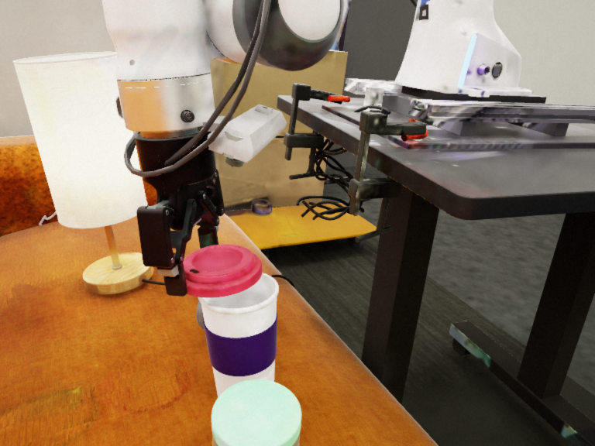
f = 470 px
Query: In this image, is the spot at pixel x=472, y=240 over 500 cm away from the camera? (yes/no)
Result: no
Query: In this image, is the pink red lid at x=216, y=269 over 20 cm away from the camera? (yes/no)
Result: yes
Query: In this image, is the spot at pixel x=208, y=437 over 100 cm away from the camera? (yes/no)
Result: no
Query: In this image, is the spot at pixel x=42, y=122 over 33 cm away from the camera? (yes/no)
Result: yes
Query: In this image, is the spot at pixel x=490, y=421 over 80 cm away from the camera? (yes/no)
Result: yes
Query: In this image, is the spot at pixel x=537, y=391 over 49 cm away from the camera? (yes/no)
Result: yes
